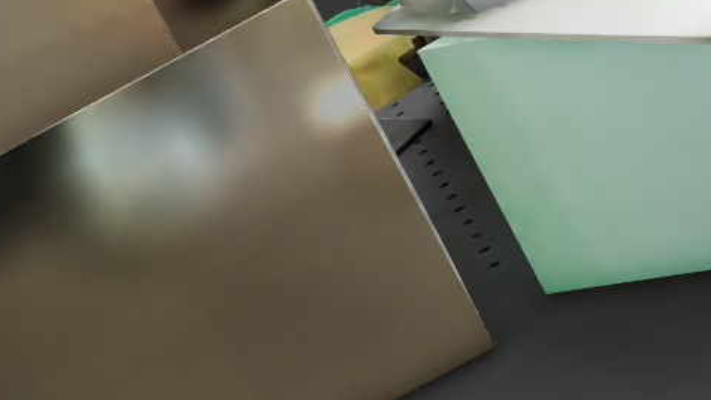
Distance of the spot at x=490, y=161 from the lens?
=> 93.9 centimeters
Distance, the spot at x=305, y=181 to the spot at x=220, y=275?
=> 5.2 centimeters
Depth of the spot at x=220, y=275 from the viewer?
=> 91.7 centimeters
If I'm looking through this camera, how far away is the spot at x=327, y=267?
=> 92.0 centimeters
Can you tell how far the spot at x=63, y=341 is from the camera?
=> 91.8 centimeters
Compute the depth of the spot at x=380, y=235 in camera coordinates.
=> 91.9 centimeters
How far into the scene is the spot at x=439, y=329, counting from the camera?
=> 93.1 centimeters
